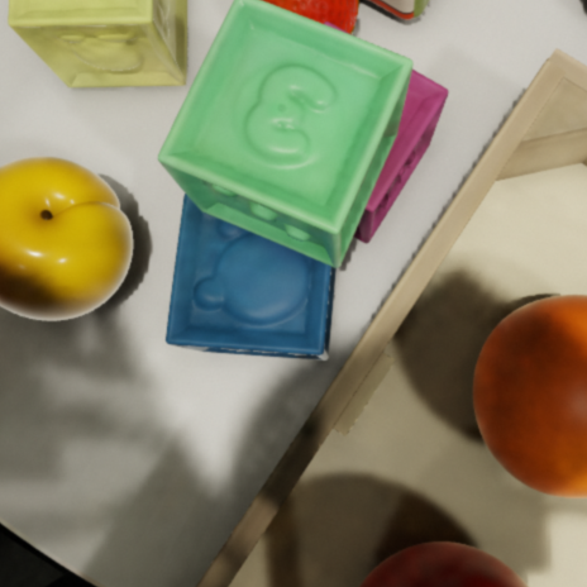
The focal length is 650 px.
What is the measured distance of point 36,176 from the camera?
241 mm

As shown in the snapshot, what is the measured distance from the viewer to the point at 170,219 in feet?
0.951

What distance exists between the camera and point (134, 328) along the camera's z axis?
0.934 ft

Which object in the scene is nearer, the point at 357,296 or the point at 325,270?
the point at 325,270

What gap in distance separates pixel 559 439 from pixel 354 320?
0.103 metres

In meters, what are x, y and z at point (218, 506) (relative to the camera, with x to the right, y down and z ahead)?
(-0.030, 0.087, 0.272)

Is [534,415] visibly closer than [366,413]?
Yes

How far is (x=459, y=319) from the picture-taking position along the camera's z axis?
27.0 centimetres

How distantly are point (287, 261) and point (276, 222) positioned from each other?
2.0cm

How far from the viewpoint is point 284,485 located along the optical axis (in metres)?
0.219

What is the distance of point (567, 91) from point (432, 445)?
5.76 inches

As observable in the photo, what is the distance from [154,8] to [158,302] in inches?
4.69

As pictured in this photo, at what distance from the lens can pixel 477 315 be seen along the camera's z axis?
26.9 cm

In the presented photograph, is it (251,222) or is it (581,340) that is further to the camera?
(251,222)

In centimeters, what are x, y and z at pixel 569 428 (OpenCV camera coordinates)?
(8.6, 4.2, 19.7)

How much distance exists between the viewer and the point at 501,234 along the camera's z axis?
273 millimetres

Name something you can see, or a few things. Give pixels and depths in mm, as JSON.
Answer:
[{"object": "yellow toy block", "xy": [82, 3], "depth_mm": 249}, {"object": "green toy block", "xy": [271, 71], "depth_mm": 184}, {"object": "yellow fruit", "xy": [57, 261], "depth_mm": 234}, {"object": "blue toy block", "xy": [225, 313], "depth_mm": 229}, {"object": "orange fruit", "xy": [580, 411], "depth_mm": 196}]

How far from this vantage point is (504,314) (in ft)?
0.881
